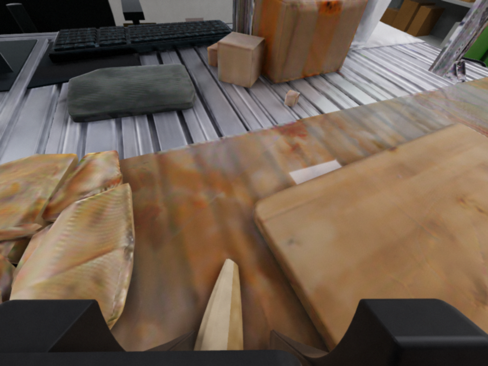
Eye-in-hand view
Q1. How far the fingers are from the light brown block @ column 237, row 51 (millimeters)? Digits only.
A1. 348

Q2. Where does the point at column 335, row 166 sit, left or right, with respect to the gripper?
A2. right

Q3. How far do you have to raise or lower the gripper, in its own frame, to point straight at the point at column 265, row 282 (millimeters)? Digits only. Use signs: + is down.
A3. -13

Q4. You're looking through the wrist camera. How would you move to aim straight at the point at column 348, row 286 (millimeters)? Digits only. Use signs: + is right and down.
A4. (81, -20)

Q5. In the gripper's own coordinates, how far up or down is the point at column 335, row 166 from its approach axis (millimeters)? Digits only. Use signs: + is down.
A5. -84

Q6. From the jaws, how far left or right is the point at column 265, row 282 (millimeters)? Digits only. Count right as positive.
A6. 24

